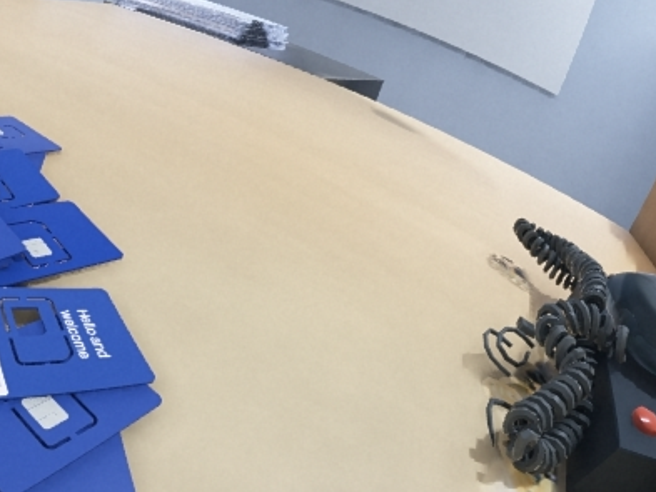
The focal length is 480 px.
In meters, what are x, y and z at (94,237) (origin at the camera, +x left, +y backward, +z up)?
(0.091, -0.172, 0.002)

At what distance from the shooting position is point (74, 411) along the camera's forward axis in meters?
0.104

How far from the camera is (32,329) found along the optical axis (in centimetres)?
11.8

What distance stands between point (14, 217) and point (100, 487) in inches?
4.61

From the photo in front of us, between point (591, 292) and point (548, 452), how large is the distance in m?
0.087

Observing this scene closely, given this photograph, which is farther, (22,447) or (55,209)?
(55,209)

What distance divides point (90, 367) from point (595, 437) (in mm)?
176

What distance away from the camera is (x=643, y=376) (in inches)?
7.09

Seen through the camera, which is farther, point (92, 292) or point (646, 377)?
point (646, 377)

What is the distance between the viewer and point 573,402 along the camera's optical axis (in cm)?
15.8

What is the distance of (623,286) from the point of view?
0.202 metres

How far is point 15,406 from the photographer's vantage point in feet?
0.308

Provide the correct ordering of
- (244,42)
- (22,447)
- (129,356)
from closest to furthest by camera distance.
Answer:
1. (22,447)
2. (129,356)
3. (244,42)

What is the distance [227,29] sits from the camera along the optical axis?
0.823 metres

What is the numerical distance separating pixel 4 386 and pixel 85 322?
0.038 metres

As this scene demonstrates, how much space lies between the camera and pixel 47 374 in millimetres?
106

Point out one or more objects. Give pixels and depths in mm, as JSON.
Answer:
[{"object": "coiled phone cord", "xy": [536, 452], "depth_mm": 144}]

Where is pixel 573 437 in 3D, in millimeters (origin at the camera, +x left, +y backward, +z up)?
(-96, -159, -74)
